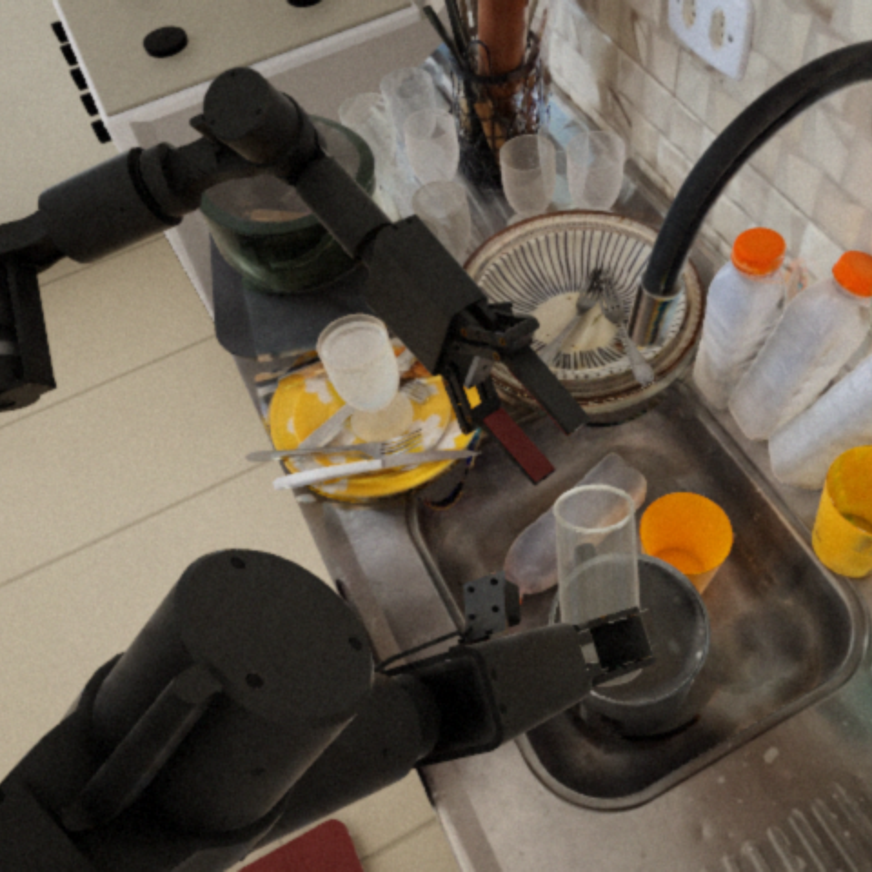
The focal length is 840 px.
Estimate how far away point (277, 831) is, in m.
0.281
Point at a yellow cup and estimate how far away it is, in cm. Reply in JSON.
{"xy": [854, 518], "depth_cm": 81.6}
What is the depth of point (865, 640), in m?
0.756
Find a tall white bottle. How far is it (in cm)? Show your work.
Pixel: (816, 322)
Edges: (769, 336), (828, 382)
Apparent span = sqrt((828 - 769)**2 + (382 - 336)**2) = 75 px
Actual span ~ 7.1 cm
Depth = focal length * actual span / apparent span = 840 * 7.1 / 75 = 79.5 cm
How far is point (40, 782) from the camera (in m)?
0.199
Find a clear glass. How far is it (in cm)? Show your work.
Pixel: (605, 549)
Edges: (557, 556), (637, 552)
Apparent span = sqrt((637 - 557)**2 + (556 - 552)**2) = 80 px
Actual span ~ 5.5 cm
Depth = focal length * actual span / apparent span = 840 * 5.5 / 80 = 57.8 cm
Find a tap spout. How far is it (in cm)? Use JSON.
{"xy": [831, 66], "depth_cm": 40.9}
